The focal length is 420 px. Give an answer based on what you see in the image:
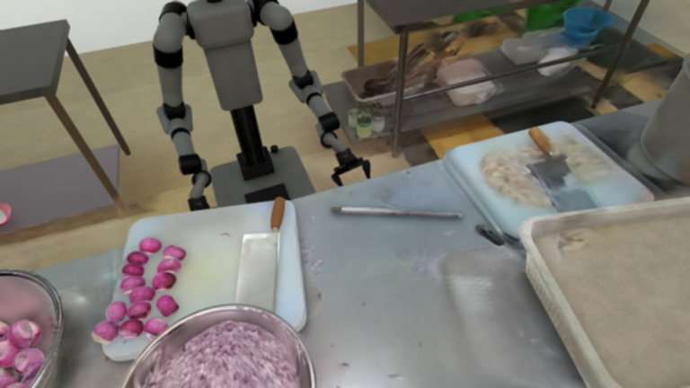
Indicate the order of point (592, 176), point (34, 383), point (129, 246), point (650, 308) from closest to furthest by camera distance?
point (34, 383), point (650, 308), point (129, 246), point (592, 176)

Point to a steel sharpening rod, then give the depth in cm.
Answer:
(337,209), 106.1 cm

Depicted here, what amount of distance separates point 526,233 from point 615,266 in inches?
6.71

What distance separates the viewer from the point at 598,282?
2.557ft

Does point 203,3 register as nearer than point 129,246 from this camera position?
No

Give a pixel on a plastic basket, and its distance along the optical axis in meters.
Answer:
(583, 358), 0.724 meters

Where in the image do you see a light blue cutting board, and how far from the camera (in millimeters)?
(505, 208), 1026 millimeters

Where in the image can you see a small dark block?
(486,233)

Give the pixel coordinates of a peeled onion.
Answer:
(22, 363)

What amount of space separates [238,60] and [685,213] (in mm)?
1381

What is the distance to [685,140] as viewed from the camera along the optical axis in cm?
104.0

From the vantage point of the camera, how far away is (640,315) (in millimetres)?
731

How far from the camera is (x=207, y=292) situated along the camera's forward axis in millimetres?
894

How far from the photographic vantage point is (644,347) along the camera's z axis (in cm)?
69.8

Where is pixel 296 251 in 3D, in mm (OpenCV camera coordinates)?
(-109, 132, 957)

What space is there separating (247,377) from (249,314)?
0.12m

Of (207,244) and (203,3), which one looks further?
(203,3)

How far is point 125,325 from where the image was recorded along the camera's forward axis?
2.701 ft

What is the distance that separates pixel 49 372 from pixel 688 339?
43.40 inches

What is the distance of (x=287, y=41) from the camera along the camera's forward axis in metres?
1.45

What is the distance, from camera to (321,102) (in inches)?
58.96

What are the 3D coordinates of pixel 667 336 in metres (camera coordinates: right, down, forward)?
(0.541, 0.239, 0.706)
